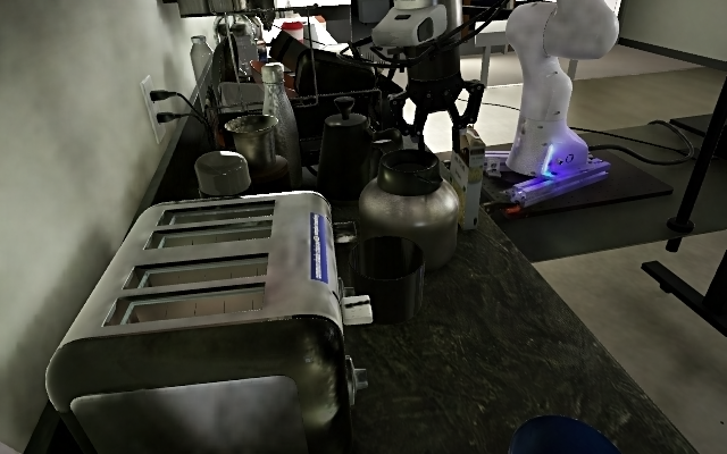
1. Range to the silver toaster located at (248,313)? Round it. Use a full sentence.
The depth of the silver toaster located at (248,313) is 0.38 meters.
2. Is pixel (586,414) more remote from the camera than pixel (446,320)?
No.
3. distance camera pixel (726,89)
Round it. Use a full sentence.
Relative to the camera, pixel (726,89) sits at a depth of 0.85 meters.
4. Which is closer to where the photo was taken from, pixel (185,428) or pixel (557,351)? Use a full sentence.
Of pixel (557,351) and pixel (185,428), the one nearer the lens is pixel (185,428).
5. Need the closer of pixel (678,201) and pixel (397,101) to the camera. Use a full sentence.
In this photo, of pixel (678,201) and pixel (397,101), the one closer to the camera is pixel (397,101).
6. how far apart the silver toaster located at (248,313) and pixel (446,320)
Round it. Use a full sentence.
The segment joining the silver toaster located at (248,313) and pixel (446,320) has a length of 0.33 meters.
